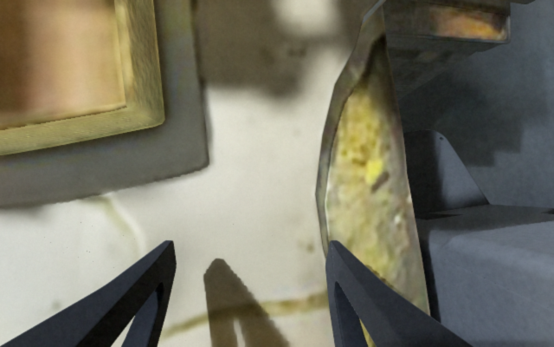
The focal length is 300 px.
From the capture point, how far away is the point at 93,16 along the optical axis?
98mm

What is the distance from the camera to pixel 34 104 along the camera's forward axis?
9.4cm

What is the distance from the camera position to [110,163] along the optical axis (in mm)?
133

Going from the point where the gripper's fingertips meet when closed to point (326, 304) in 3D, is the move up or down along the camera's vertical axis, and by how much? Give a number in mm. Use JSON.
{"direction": "down", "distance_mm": 30}

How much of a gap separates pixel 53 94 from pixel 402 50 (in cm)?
53.7

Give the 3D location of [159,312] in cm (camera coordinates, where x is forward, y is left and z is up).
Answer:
(9.9, 3.9, -4.6)

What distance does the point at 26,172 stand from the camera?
5.13 inches

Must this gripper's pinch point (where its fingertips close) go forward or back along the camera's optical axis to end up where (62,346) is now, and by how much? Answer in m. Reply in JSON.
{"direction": "back", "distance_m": 0.059}

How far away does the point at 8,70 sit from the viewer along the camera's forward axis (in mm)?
94

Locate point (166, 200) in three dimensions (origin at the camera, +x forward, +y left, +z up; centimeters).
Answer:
(13.4, 5.0, -1.2)

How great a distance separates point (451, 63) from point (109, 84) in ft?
2.092

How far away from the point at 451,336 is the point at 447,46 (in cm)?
54.5

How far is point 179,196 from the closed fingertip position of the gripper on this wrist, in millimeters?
45

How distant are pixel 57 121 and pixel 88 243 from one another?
2.37 inches

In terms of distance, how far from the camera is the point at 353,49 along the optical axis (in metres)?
0.145

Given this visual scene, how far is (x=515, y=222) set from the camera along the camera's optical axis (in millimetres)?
266

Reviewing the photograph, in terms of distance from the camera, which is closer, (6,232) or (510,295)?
(6,232)

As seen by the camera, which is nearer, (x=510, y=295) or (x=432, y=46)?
(x=510, y=295)

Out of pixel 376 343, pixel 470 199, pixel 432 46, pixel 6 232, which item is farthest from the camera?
pixel 470 199

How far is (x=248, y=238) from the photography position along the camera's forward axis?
0.445ft

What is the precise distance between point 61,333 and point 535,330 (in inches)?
7.76

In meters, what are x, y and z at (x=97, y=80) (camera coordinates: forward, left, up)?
(0.097, 0.059, 0.031)

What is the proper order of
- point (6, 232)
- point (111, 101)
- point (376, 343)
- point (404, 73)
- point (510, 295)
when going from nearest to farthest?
point (376, 343) → point (111, 101) → point (6, 232) → point (510, 295) → point (404, 73)

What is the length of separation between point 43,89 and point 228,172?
72 mm

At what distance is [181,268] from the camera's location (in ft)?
0.436

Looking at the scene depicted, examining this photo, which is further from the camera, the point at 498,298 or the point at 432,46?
the point at 432,46

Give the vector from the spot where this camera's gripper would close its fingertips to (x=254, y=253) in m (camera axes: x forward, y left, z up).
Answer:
(0.021, 0.001, -0.006)
